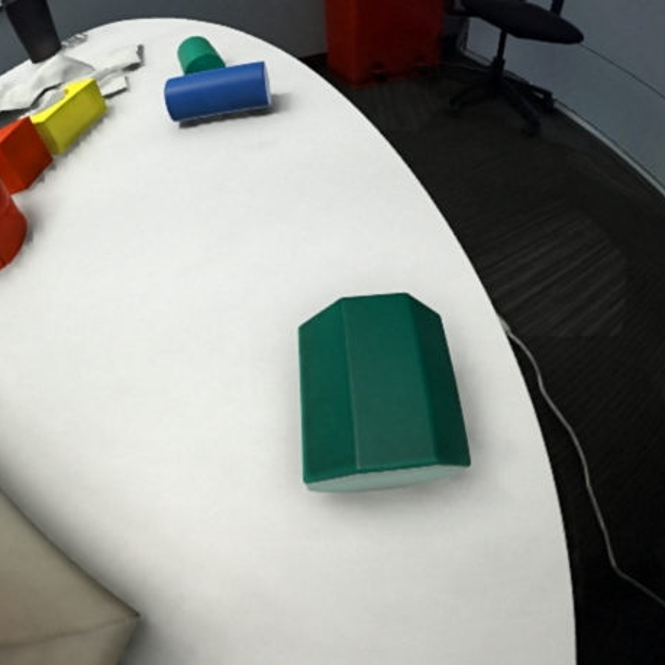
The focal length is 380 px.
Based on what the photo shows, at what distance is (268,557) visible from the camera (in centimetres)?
9.3

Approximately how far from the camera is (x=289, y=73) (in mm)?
229

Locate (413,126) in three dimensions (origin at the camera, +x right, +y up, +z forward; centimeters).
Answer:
(34.2, 81.9, 135.9)

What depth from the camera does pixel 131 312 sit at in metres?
0.13

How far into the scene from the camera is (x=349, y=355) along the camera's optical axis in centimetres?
8.0

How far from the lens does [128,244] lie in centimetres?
15.0

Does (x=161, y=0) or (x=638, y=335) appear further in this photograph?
(x=161, y=0)

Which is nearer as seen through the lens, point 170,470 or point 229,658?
point 229,658

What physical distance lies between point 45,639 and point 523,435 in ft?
0.45

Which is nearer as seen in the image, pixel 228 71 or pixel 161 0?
pixel 228 71

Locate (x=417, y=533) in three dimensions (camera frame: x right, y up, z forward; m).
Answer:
(0.025, -0.056, 0.095)

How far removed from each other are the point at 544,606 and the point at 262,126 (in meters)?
0.25

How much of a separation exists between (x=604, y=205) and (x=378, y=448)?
5.189ft

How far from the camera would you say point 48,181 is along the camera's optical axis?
0.18 m

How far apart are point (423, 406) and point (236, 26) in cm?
192.0

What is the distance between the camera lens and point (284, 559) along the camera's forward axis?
0.303ft

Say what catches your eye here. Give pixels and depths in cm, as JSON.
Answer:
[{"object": "chair", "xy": [515, 12], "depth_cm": 96.8}, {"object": "red bin", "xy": [367, 5], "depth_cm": 118.4}, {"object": "yellow notched block", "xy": [73, 125], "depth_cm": 19.5}, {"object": "blue cylinder", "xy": [248, 87], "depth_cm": 18.0}, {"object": "green octagonal block", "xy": [360, 360], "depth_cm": 8.0}]

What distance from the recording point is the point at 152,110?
214 millimetres
